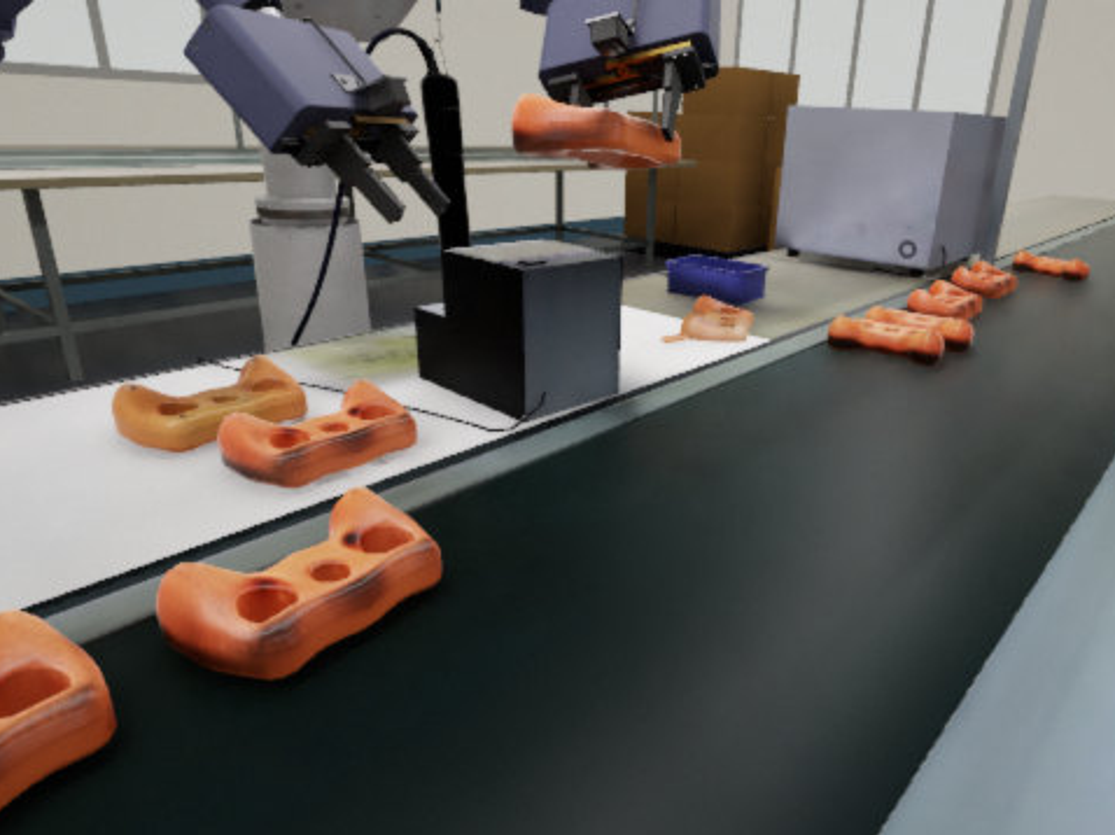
Q: Set the gripper width for the boxy machine located at [563, 306]: how wide is it?
[a] 21.3 cm [b] 12.7 cm [c] 4.5 cm [d] 7.5 cm
A: a
Q: Which of the boxy machine located at [563, 306] and the grey rectangular machine located at [910, 162] is at the front, depth-wise?
[a] the boxy machine [b] the grey rectangular machine
A: a
Q: How far does the camera sit from the orange controller shell located at [173, 423]?
[a] 41.3 cm [b] 27.7 cm [c] 61.6 cm
A: c
